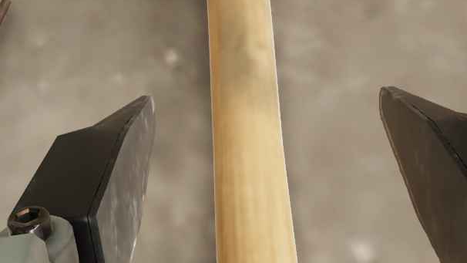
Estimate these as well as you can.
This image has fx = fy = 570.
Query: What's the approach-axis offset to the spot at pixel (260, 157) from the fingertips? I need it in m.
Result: 0.045 m.
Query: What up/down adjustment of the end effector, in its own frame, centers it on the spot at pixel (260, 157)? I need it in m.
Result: 0.041 m down.
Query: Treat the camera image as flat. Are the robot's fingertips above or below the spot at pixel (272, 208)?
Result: Above.
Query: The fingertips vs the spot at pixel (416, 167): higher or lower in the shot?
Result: Higher.
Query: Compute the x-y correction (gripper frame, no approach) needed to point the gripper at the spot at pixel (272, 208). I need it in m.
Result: 0.004 m right; 0.053 m down.
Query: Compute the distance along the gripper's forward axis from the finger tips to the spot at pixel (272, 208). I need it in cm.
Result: 3.2 cm.
